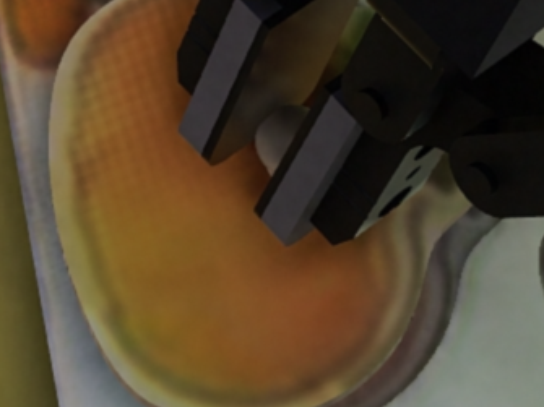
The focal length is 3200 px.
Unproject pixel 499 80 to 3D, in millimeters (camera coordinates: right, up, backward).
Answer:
(29, 16, -411)

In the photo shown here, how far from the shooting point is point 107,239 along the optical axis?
1.516 ft

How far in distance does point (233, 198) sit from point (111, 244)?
0.019m

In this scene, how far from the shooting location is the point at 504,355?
47.1cm

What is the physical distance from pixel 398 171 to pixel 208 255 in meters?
0.043

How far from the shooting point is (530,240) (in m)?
0.477

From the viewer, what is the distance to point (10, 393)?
477 mm

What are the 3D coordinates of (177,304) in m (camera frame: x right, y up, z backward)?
(-0.014, -0.014, -0.460)

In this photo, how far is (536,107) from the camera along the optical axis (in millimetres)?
407

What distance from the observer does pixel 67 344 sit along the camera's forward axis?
472 mm

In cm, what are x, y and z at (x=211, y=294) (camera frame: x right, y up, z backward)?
(-0.9, -1.3, -46.0)

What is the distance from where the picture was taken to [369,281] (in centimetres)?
46.2

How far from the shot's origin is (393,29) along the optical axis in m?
0.397

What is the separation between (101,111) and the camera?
18.44 inches

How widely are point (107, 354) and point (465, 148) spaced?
75mm
